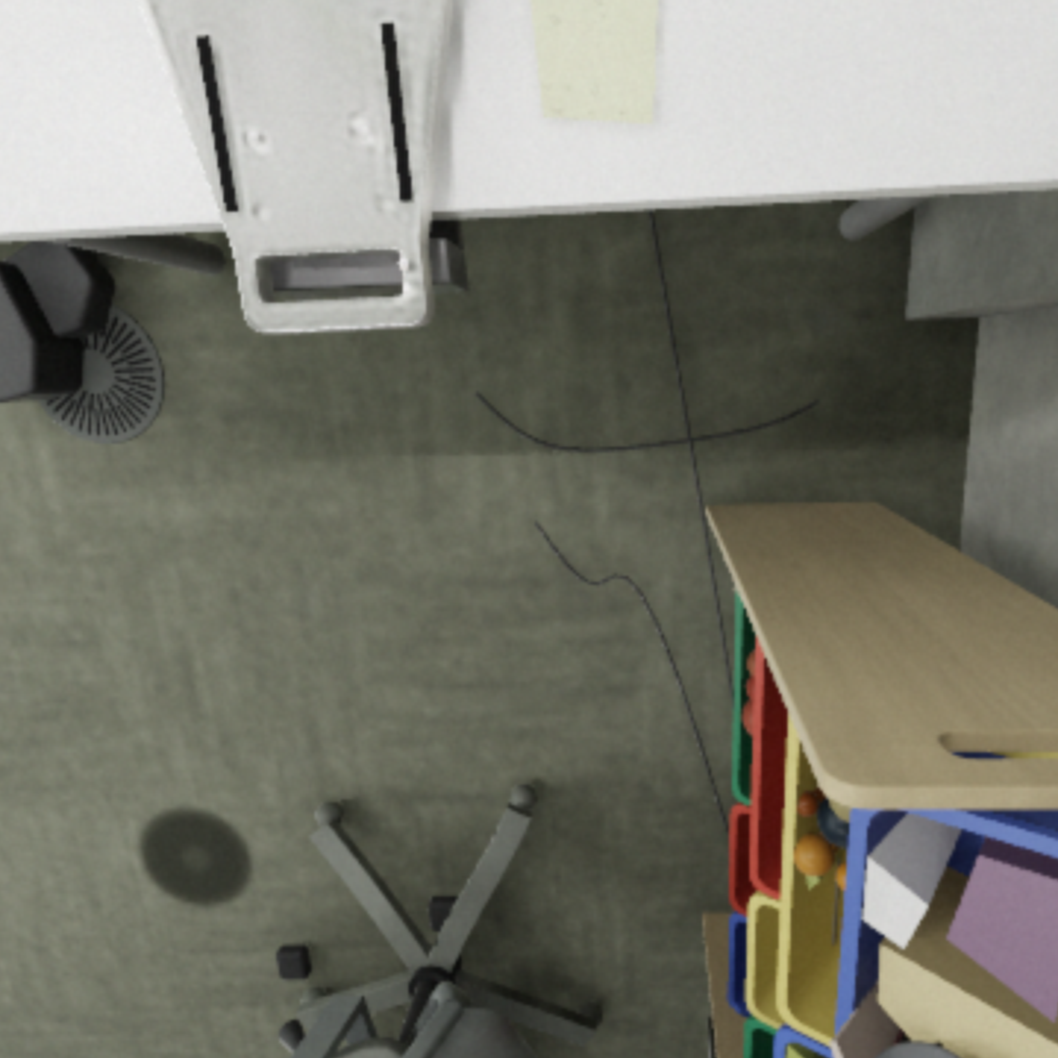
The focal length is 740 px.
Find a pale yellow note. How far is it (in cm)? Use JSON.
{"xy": [577, 16], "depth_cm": 44.6}
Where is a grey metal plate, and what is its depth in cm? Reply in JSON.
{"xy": [330, 110], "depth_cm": 44.9}
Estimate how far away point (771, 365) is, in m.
1.205
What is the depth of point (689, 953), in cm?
153.3
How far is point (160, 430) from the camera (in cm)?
127.7
